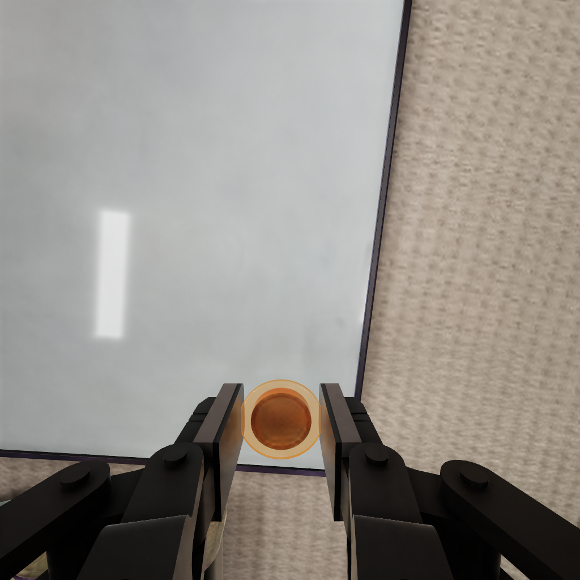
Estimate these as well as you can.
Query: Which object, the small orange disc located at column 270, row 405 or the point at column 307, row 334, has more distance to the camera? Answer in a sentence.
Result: Of the small orange disc located at column 270, row 405 and the point at column 307, row 334, the camera is farther from the point at column 307, row 334.
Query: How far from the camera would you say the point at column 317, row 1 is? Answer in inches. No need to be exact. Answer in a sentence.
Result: The camera sees the point at column 317, row 1 at a depth of 5 in.
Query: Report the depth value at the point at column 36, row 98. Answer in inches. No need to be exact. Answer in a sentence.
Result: The point at column 36, row 98 is at a depth of 6 in.
